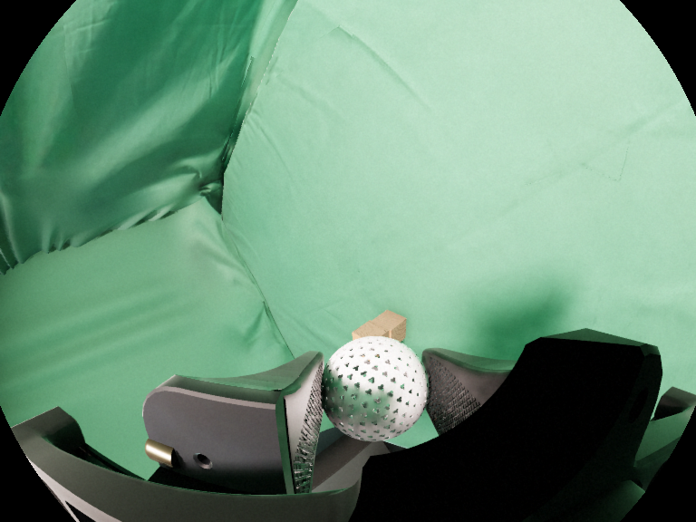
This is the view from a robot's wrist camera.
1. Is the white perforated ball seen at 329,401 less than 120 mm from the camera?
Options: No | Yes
Yes
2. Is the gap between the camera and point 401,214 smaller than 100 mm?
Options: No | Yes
No
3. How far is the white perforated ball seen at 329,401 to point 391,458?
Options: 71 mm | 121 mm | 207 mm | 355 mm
71 mm
